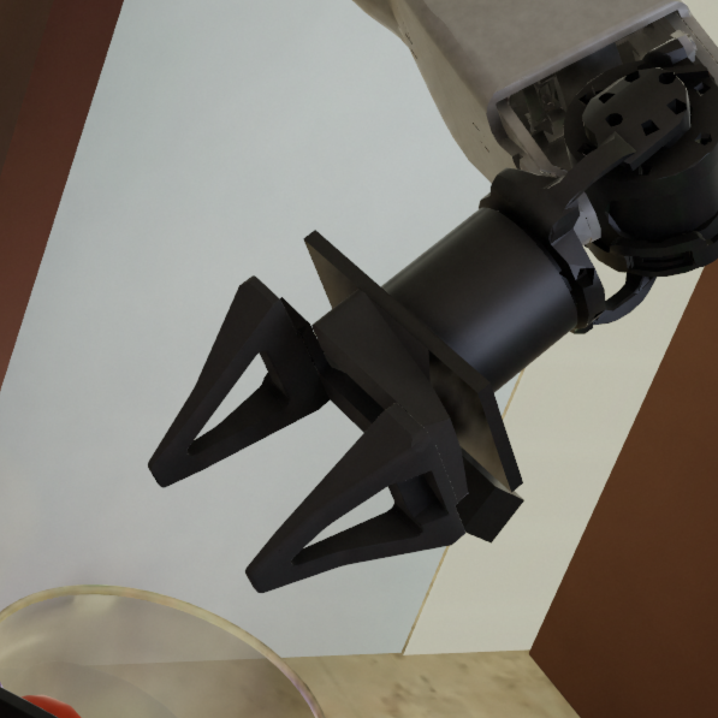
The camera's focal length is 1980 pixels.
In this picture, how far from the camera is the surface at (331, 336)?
0.705 m.
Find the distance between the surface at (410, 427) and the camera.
0.674 m.
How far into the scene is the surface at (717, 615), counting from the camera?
2.418 m.
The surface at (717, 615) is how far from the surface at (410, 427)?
1.815 m.
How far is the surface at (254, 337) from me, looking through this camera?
0.718 m.
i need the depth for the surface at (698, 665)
2.441 m.
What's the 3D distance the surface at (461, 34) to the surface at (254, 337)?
0.157 m.
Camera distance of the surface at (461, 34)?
0.779 m.
